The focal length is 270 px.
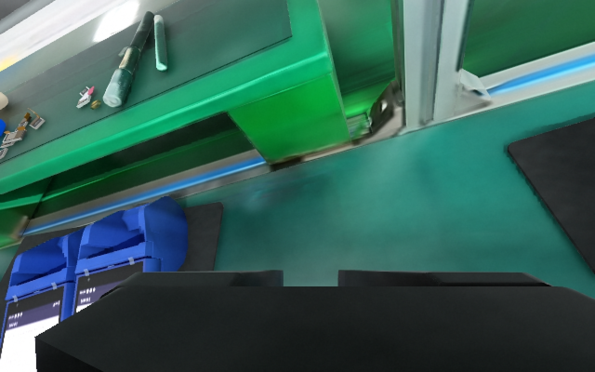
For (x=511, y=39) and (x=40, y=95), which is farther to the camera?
(x=40, y=95)

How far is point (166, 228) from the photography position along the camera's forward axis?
0.26m

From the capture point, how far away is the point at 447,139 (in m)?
0.24

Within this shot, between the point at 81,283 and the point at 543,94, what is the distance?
428 millimetres

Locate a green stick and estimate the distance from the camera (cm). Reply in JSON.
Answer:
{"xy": [162, 64], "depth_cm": 25.4}

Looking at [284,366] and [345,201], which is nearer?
[284,366]

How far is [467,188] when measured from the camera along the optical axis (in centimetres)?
21.1

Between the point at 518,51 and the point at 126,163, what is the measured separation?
19.75 inches

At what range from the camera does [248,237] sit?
26.3cm

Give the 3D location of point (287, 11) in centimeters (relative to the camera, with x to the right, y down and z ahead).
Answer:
(-0.8, -15.0, 23.2)

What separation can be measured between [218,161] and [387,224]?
0.21m

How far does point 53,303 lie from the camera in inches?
9.53

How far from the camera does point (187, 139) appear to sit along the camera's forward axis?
381 millimetres

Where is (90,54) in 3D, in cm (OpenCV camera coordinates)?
(-29.3, -18.6, 38.1)

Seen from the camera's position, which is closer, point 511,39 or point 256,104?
point 256,104

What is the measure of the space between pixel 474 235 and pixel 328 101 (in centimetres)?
14.9

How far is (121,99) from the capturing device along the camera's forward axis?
0.828ft

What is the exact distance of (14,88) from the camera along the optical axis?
446mm
